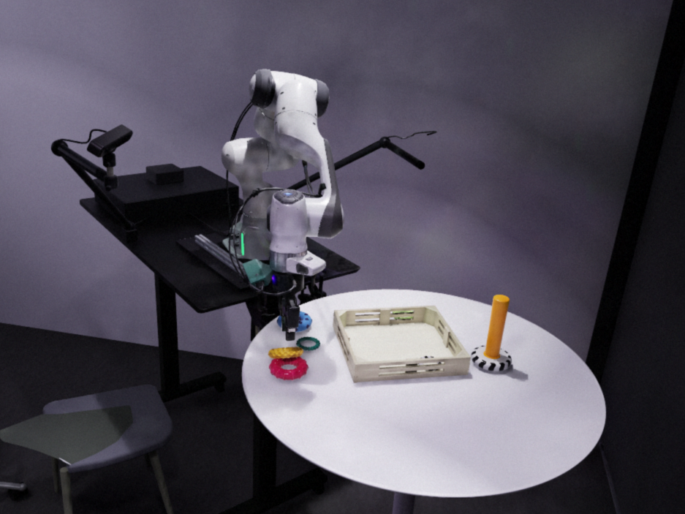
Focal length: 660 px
<question>Distance from camera: which is greater, the grey-green flat panel near (64,439) or the wooden tray near (409,339)?</question>
<answer>the grey-green flat panel</answer>
<question>From the camera's point of view, is the red ring near (302,363) or the surface at (262,202) farther away?</question>
<answer>the surface at (262,202)</answer>
<question>The surface at (664,453) closer than 5 m to the lens? Reply YES or NO.</question>
<answer>YES</answer>
<question>What's the range from the camera to the orange post near (485,356)?</question>
<answer>1.70 m</answer>
<question>Quick one: depth of the surface at (328,44)?</question>
<answer>2.91 m</answer>
